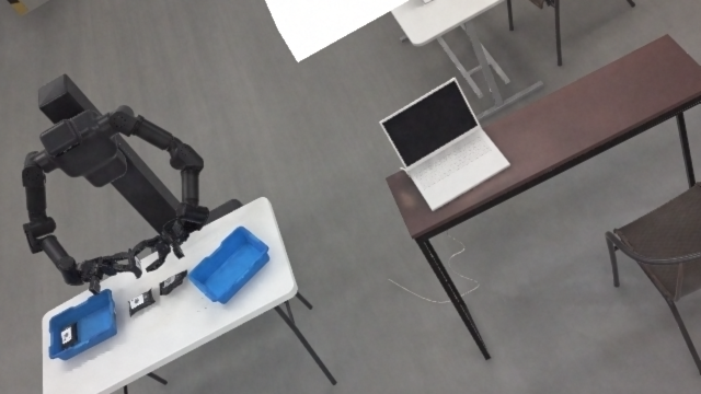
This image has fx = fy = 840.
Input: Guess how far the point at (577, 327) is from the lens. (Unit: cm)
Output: 362
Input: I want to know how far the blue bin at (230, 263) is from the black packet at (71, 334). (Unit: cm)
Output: 78
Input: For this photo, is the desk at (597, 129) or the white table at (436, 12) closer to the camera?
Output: desk
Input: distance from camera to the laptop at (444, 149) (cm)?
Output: 323
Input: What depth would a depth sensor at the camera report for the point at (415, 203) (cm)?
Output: 314
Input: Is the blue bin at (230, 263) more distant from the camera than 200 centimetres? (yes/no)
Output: yes
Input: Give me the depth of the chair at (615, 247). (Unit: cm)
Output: 335
